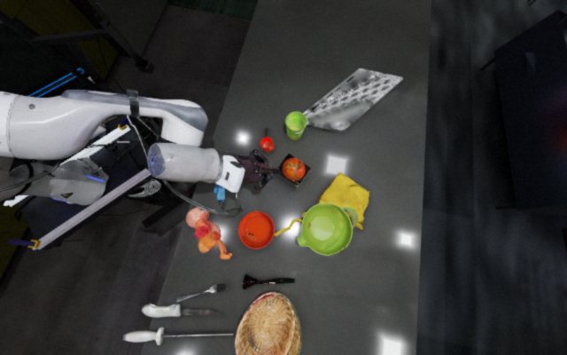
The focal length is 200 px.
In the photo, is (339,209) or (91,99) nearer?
(91,99)

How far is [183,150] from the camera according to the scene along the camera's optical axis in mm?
421

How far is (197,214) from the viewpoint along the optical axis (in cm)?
74.6

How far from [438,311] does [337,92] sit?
186.9cm

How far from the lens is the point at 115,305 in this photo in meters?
1.522

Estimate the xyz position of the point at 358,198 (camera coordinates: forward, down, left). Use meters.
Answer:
(0.809, 0.086, -0.309)

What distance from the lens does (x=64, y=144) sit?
35.6 cm

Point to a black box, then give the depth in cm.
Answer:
(296, 174), 74.7 cm

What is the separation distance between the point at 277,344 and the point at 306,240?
14.47 inches

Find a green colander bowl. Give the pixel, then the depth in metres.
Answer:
(326, 230), 0.801 metres

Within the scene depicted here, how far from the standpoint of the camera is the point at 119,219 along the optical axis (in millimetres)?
1677

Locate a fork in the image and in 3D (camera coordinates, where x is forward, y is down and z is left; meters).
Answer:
(213, 288), at (0.742, 0.420, 0.266)

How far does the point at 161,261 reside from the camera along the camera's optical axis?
1.605 metres

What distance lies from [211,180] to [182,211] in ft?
4.719

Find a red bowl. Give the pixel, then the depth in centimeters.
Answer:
(254,220), 79.9 centimeters

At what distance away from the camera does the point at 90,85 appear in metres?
0.953

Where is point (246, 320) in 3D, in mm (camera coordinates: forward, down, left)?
(692, 504, 130)

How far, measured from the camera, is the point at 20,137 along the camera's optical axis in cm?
31.9

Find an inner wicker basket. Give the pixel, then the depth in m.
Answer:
(270,327), 0.706 m

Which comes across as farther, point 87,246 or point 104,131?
point 87,246

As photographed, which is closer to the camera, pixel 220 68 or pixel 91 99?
pixel 91 99

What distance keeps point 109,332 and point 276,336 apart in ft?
5.315
